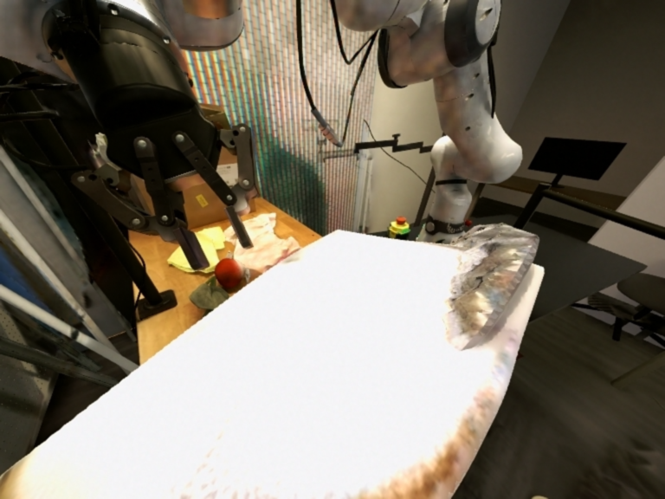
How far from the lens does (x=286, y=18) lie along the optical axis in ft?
3.562

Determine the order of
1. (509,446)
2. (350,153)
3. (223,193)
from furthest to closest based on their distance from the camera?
1. (350,153)
2. (509,446)
3. (223,193)

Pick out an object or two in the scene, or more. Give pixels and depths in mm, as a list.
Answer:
- round red toy (227,275): 524 mm

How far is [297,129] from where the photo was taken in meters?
1.391

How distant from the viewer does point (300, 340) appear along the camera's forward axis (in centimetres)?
13.1

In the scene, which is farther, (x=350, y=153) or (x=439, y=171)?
(x=350, y=153)

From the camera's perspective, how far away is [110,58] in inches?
5.30

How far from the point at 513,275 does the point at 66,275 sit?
182.4cm

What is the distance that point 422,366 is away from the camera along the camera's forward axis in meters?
0.110

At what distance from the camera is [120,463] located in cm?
8.6

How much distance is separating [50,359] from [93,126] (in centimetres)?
91.7

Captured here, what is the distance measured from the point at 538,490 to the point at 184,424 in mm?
1555

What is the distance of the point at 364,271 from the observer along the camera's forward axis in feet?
0.588

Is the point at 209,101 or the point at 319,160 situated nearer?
the point at 209,101

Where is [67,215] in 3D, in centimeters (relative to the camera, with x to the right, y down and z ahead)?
(-114.2, -14.8, 85.4)

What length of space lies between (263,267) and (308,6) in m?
1.520

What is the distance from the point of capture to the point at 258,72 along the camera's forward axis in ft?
3.669

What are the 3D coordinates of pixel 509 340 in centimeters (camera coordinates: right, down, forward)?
(10.4, 5.4, 11.6)
